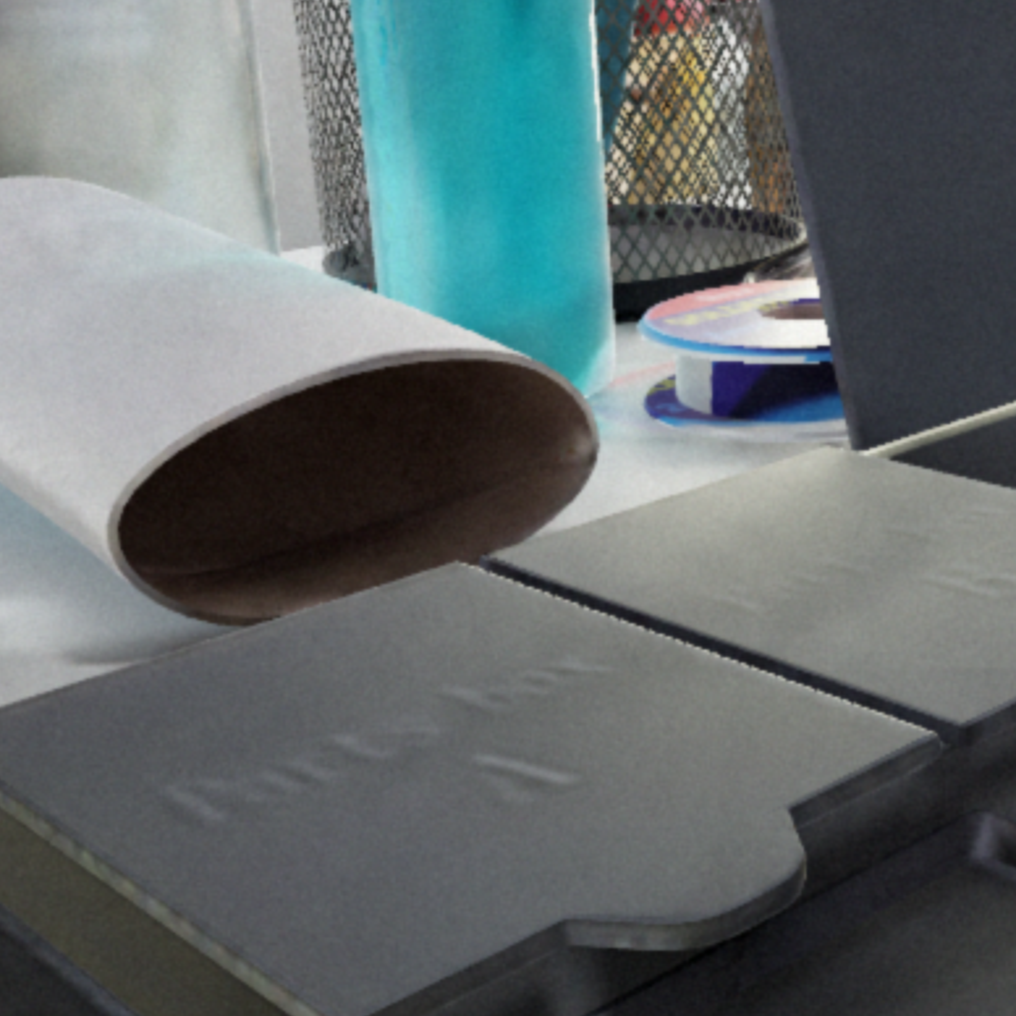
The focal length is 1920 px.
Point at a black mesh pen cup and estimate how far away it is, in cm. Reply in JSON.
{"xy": [642, 247], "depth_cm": 34.2}
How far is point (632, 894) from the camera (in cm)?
10.0
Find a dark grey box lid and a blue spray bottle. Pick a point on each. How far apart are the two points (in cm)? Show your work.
Dark grey box lid: at (257, 810), depth ≈ 11.1 cm
Blue spray bottle: at (511, 108), depth ≈ 22.8 cm
Gap across the image ≈ 6.0 cm
Depth gap = 22.8 − 11.1 = 11.7 cm
Distance = √(gap across the image² + depth gap²) = √(6.0² + 11.7²) = 13.1 cm
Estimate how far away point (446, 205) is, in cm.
23.0
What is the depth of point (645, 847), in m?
0.104
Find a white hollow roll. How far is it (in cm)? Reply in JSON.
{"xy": [134, 378], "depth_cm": 17.4}
